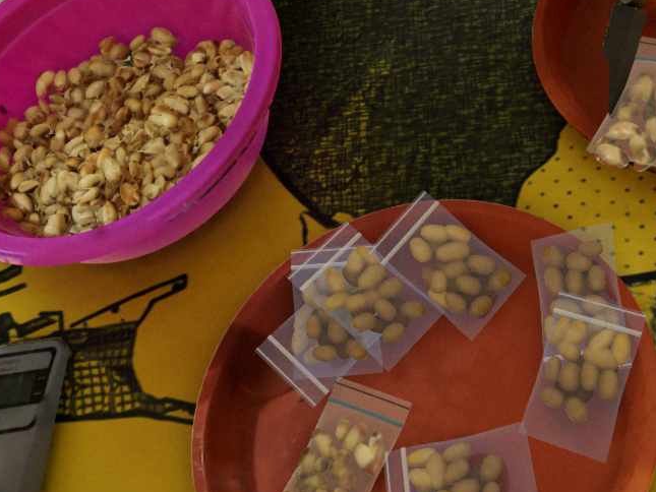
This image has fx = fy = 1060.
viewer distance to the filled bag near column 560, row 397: 0.541 m
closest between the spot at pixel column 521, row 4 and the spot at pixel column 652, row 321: the spot at pixel column 652, row 321
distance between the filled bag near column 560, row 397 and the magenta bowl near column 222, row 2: 0.359 m
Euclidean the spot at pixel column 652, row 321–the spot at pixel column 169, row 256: 0.311 m
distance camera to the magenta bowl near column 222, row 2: 0.721 m
